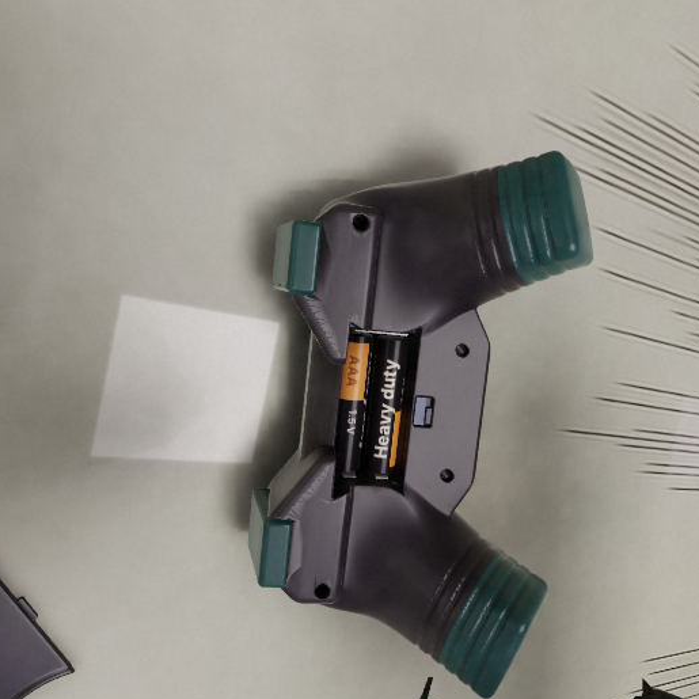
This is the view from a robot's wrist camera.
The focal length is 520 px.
Work out how far the u-shaped gadget near 365,553 is from the camera's viewpoint.
16.4 cm
depth of the dark grey battery cover near 16,660
15.8 cm
Depth check: which is nearer the camera, the black battery near 353,397 or the spot at pixel 504,44?
The black battery near 353,397
Need to know if the spot at pixel 230,316 is further from the camera than the spot at pixel 69,132.
Yes
Quick one: depth of the spot at pixel 60,133?
14.4 cm
What's the depth of the spot at pixel 459,668 in this frame?
15.5 cm
